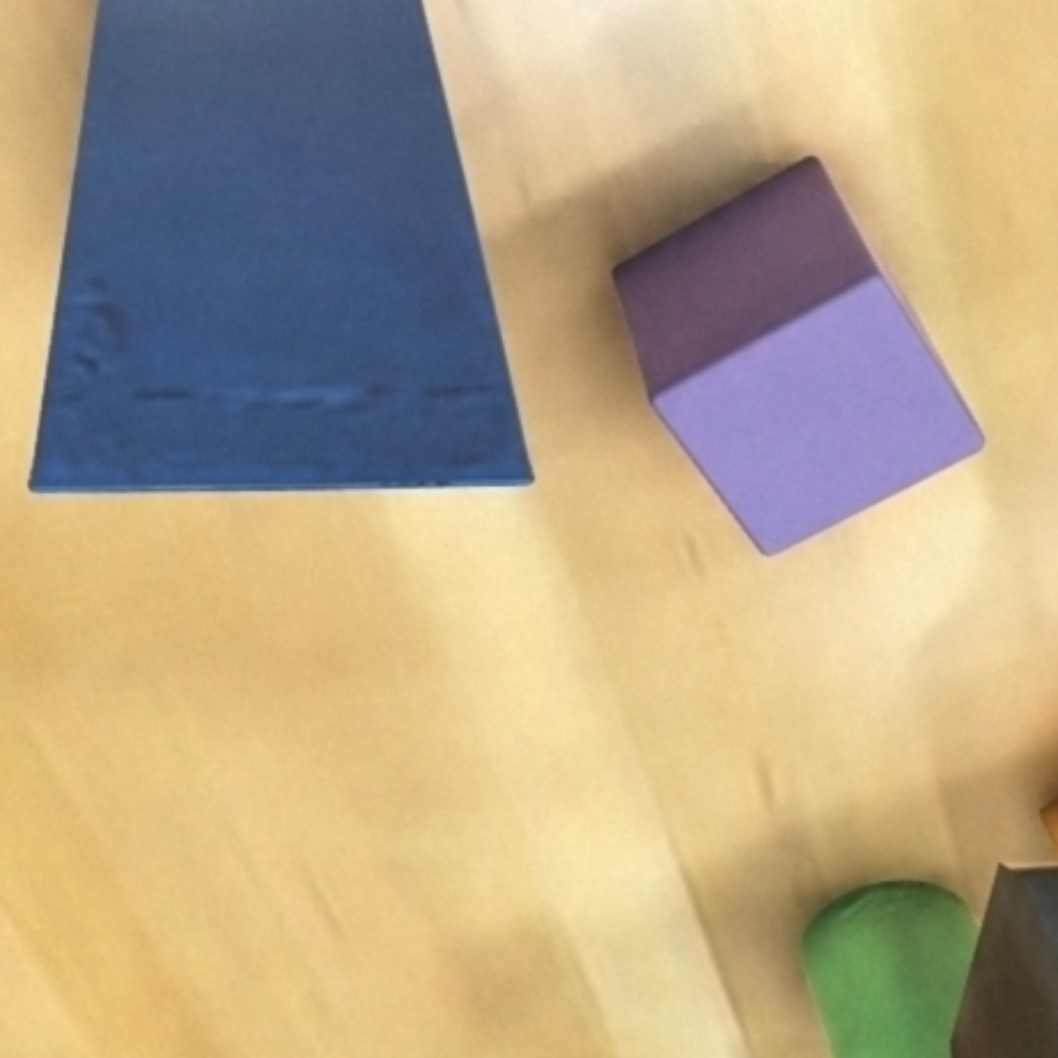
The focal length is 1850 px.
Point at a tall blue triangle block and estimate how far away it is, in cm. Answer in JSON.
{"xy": [246, 17], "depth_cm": 19.9}
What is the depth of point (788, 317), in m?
0.260
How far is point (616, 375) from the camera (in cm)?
30.9
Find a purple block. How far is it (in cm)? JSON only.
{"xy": [774, 322], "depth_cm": 26.2}
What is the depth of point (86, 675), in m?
0.343
